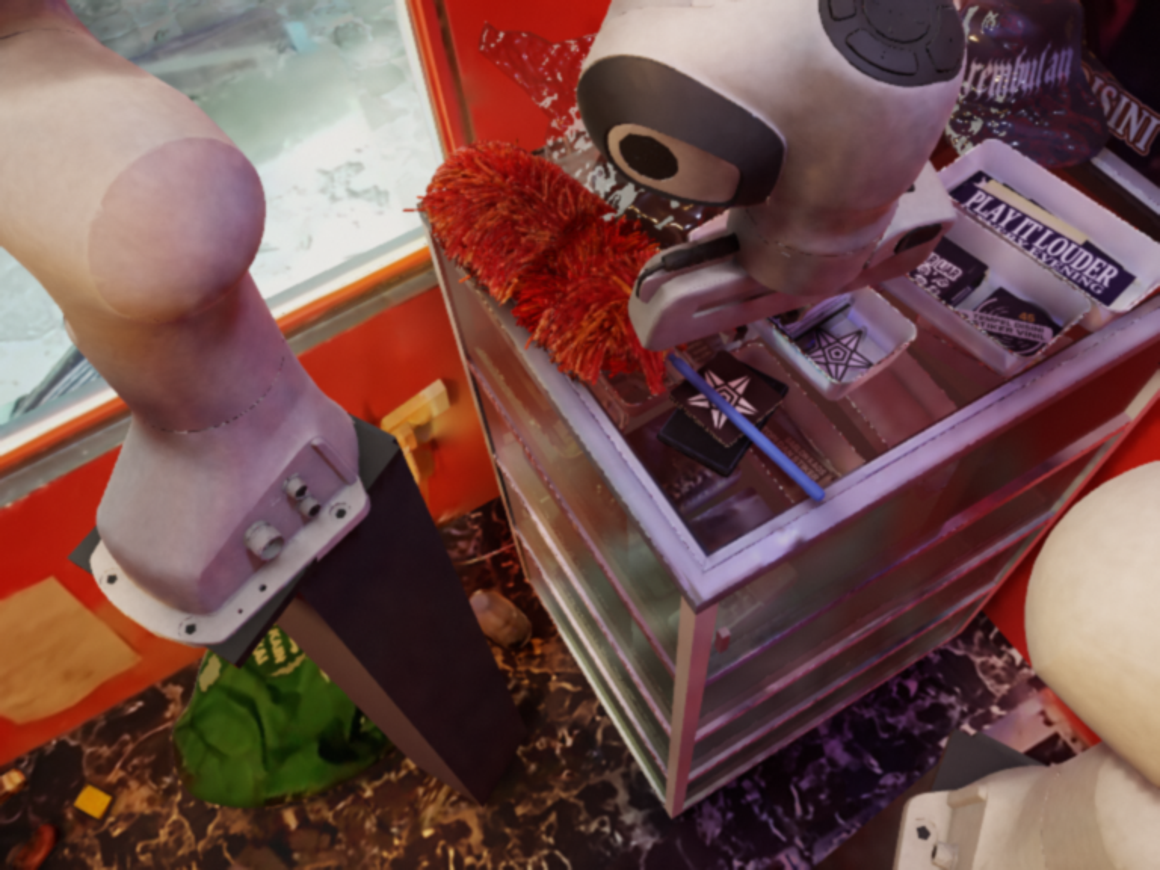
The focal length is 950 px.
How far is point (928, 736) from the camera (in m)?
1.577
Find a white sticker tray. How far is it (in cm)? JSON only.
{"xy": [1142, 260], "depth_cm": 78.7}
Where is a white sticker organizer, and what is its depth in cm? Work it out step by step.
Position in the image: (1041, 293)
Endpoints: (952, 339), (1018, 250)
Size in the image = √((1018 - 952)² + (339 - 250)²) = 111 px
Real size ≈ 9.0 cm
Depth = focal length · real size / size in the image = 950 · 9.0 / 111 = 77.0 cm
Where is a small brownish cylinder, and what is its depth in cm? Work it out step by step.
Position in the image: (500, 624)
Endpoints: (474, 592), (525, 643)
Size in the image = √((525 - 474)² + (643 - 592)²) = 72 px
Real size ≈ 12.9 cm
Depth = focal length · real size / size in the image = 950 · 12.9 / 72 = 170.2 cm
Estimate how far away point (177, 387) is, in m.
0.573
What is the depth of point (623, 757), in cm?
159.1
